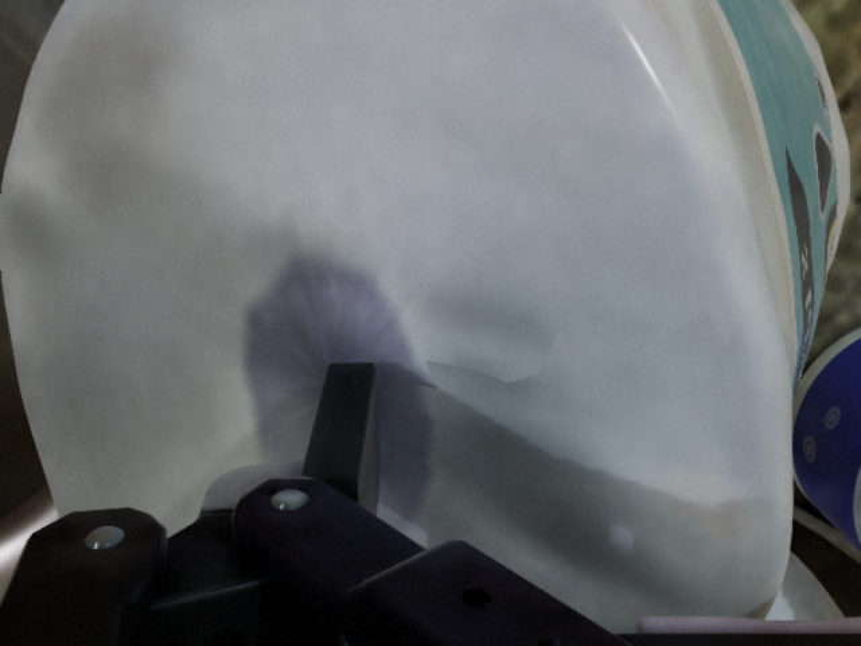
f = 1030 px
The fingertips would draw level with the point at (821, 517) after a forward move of 27.9cm.
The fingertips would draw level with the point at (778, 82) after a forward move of 6.6cm.
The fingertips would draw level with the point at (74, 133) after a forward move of 0.9cm.
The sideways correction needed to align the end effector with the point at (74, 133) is 9.3cm left.
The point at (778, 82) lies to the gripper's right.
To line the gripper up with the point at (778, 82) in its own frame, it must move 3.8cm up.
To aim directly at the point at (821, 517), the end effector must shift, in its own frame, down.
